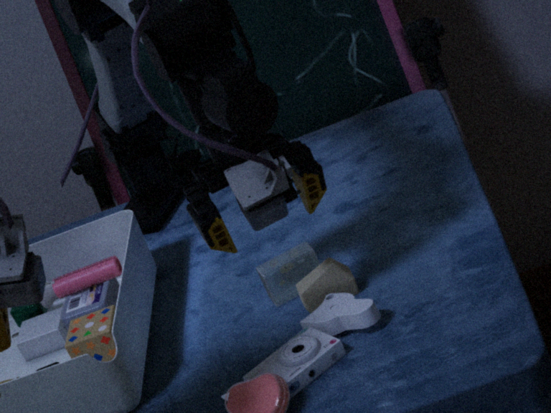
Of the spot at pixel (81,397) and the spot at pixel (59,315), nearest the camera position is the spot at pixel (81,397).
The white power adapter at (34,333) appears at a camera distance of 1.43 metres.
The depth at the pink roller at (70,287) is 1.45 metres.
